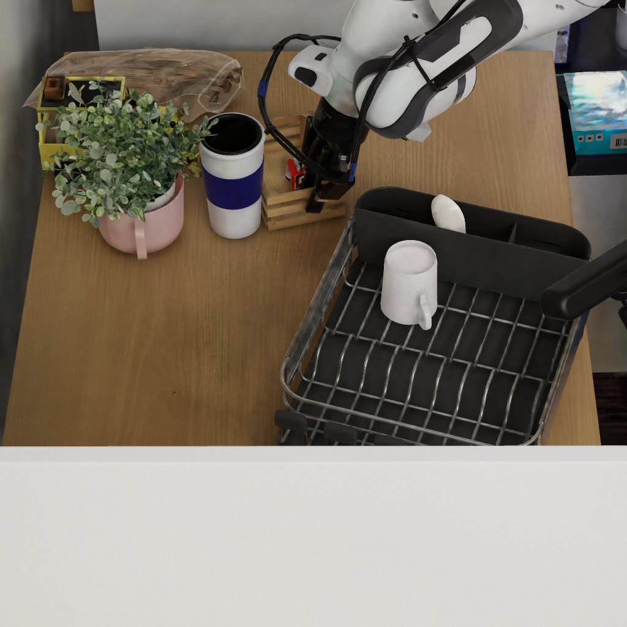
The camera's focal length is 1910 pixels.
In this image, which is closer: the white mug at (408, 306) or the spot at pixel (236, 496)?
The spot at pixel (236, 496)

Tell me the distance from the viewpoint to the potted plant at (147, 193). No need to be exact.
About 2.4 m

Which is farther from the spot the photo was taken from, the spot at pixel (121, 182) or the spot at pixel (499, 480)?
The spot at pixel (121, 182)

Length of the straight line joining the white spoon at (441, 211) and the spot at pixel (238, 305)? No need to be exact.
About 0.3 m

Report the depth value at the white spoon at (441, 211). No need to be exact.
About 2.4 m

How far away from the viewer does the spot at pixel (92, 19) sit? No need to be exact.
About 3.8 m

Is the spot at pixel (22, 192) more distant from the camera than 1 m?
Yes

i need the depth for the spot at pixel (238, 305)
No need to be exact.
About 2.5 m

